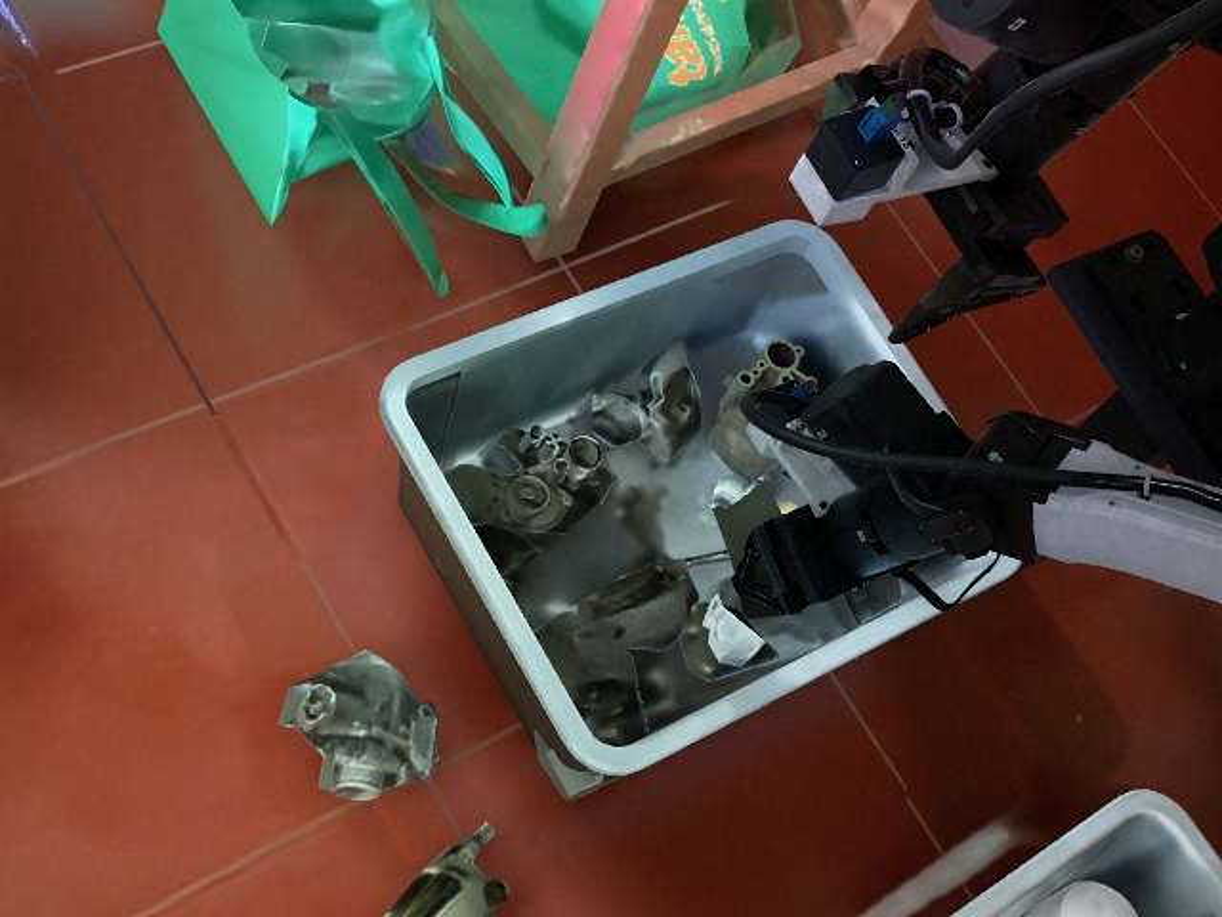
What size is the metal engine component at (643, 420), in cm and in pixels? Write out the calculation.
Actual span ≈ 8.1 cm
Opposite edges: (607, 444), (696, 386)
Apparent span = sqrt((696 - 607)^2 + (444 - 386)^2) = 106 px
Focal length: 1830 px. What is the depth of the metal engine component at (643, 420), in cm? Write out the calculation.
Depth = focal length * actual span / apparent span = 1830 * 8.1 / 106 = 139.8 cm
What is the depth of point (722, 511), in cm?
134.4
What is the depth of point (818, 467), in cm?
124.8
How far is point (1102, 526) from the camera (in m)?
1.05
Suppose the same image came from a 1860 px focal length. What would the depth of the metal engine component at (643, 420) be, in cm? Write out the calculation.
Depth = focal length * actual span / apparent span = 1860 * 8.1 / 106 = 142.1 cm
